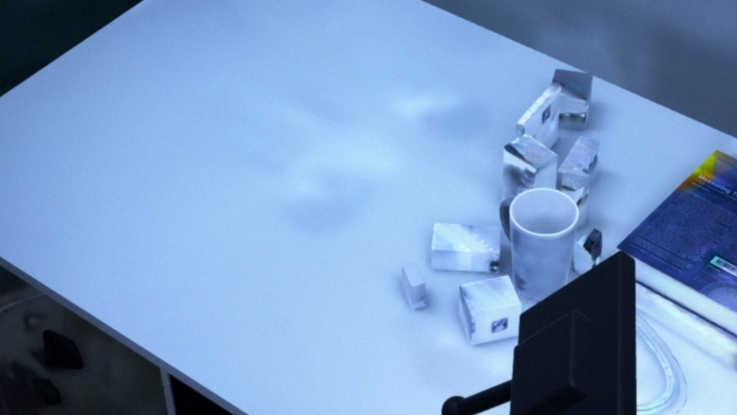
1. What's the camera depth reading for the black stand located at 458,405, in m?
The distance from the camera to the black stand located at 458,405 is 1.42 m.
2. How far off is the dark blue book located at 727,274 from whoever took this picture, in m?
Relative to the camera, the dark blue book located at 727,274 sits at a depth of 1.87 m.
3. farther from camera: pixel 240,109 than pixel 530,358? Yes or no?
yes
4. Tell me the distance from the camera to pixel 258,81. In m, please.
Relative to the camera, pixel 258,81 sits at a depth of 2.30 m.
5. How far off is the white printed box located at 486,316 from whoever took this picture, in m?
The white printed box located at 486,316 lies at roughly 1.87 m from the camera.
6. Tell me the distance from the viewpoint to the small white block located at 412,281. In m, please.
In this image, the depth of the small white block located at 412,281 is roughly 1.92 m.
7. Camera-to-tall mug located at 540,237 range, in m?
In camera coordinates, the tall mug located at 540,237 has a depth of 1.86 m.
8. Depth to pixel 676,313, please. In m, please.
The distance between the lens and pixel 676,313 is 1.89 m.
